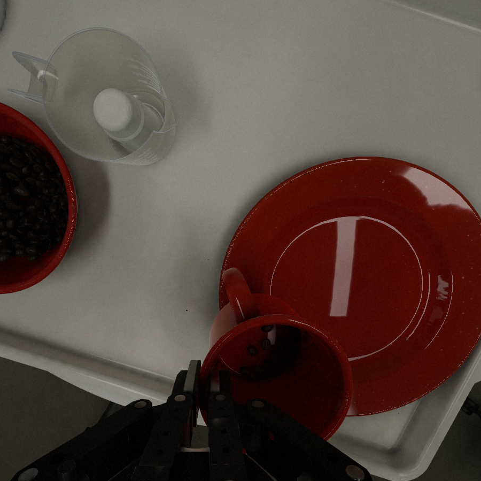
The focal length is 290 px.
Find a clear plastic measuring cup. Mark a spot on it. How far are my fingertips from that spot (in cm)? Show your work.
Where the fingertips would meet: pixel (205, 373), depth ≈ 19.1 cm
Clear plastic measuring cup: pixel (121, 69), depth ≈ 23.8 cm
Forward = object depth − fingertip depth = 23.8 − 19.1 = 4.7 cm
Right of the fingertips ≈ -7.1 cm
Down from the fingertips ≈ -22.9 cm
Straight-line distance = √(forward² + right² + down²) = √(4.7² + (-7.1)² + (-22.9)²) = 24.4 cm
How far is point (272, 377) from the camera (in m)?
0.250
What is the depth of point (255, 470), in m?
0.105
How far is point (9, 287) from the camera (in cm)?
26.0
